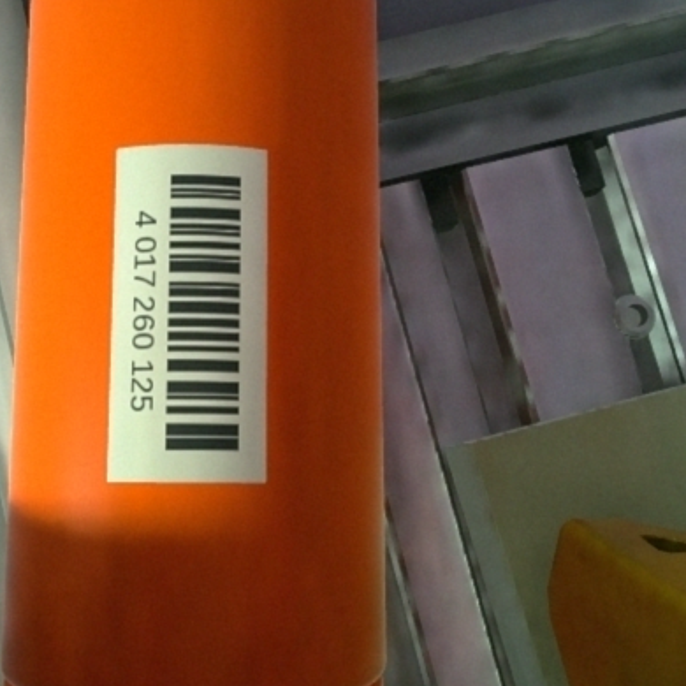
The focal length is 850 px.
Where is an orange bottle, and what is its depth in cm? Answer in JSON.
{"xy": [146, 380], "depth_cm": 9.0}
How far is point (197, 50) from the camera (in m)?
0.095
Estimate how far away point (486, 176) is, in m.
0.165
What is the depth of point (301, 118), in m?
0.098
